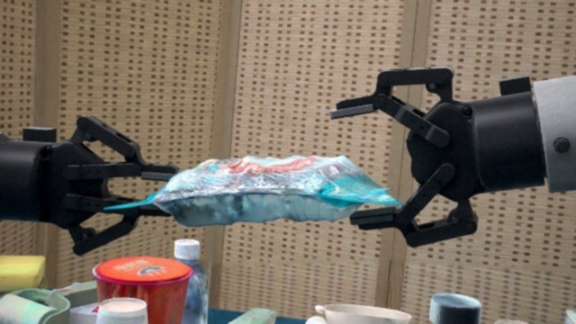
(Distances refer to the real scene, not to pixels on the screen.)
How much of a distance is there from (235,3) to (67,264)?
75.4 centimetres

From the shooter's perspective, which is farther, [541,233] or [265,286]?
[265,286]

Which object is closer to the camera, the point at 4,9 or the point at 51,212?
the point at 51,212

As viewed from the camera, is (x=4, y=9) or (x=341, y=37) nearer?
(x=4, y=9)

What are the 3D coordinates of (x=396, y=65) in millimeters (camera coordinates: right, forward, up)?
(247, 1622, 220)

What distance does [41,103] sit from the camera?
149.3 centimetres

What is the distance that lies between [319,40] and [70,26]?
569 millimetres

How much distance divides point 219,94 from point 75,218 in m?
1.174

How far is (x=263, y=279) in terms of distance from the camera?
181.6 centimetres

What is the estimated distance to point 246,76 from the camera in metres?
1.802

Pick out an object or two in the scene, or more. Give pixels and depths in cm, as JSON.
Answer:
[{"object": "teal plastic bag", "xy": [264, 182], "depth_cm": 59.5}]

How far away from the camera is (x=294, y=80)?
5.710 ft

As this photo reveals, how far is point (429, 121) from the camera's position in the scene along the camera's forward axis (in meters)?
0.571

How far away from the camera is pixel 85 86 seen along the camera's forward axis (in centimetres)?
156.8

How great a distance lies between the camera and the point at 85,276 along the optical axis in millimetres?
1628

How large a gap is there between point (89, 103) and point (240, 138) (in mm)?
406

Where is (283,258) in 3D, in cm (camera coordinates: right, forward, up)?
(-1.2, 178.6, -24.3)

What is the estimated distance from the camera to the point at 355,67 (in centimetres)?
166.7
